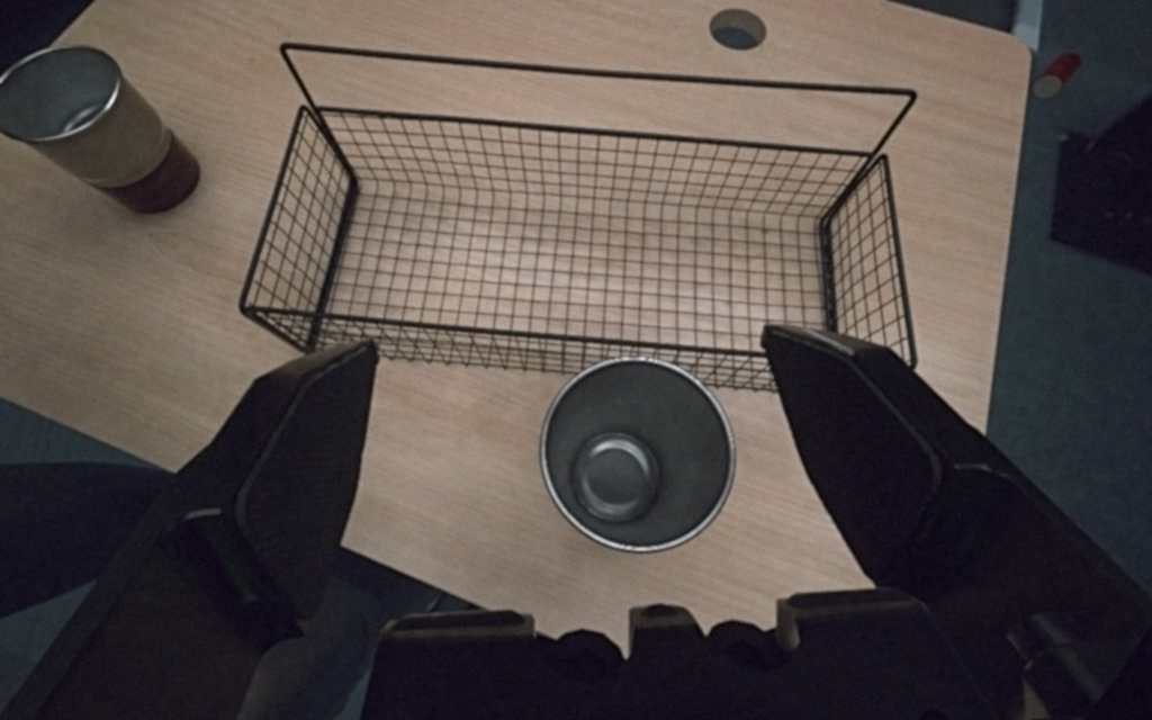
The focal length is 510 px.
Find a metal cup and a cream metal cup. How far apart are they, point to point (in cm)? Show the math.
Metal cup: at (665, 486), depth ≈ 30.8 cm
Cream metal cup: at (106, 110), depth ≈ 31.0 cm
Offset in the image plane ≈ 41.2 cm
Depth offset = 31.0 − 30.8 = 0.2 cm
Total distance = √(offset in the image plane² + depth offset²) = √(41.2² + 0.2²) = 41.2 cm
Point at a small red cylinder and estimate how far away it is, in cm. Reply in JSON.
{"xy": [1050, 81], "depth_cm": 119.9}
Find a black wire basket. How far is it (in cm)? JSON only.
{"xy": [468, 62], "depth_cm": 28.3}
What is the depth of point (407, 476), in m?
0.323
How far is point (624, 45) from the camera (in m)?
0.446
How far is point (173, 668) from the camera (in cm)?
5.5
